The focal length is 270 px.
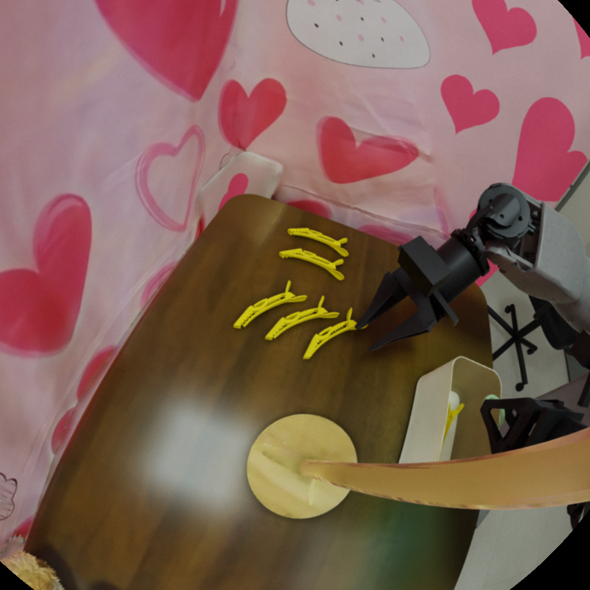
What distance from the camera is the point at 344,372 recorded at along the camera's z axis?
0.366 metres

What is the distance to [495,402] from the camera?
0.222 metres

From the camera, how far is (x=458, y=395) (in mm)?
376

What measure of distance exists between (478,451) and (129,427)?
17.95 inches

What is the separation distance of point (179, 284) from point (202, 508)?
1.018ft

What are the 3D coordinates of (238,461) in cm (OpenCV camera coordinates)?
(-6.1, 19.7, 27.6)

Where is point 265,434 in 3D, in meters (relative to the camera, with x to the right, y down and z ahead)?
(-0.032, 0.165, 0.293)

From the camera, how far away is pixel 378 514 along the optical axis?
0.871 feet

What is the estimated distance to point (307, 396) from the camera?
33.7 cm

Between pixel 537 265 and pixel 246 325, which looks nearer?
pixel 537 265

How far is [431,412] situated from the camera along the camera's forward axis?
299mm

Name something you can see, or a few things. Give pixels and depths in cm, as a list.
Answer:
- yellow hair clip [247, 315]: 36.8 cm
- wooden stand [303, 458]: 28.5 cm

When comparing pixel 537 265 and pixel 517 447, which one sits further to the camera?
pixel 537 265

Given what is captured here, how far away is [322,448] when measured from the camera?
0.973 ft

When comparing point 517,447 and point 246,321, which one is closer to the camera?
point 517,447

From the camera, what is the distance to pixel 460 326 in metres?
0.455

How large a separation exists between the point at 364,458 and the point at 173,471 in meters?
0.235

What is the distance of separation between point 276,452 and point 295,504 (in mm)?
70
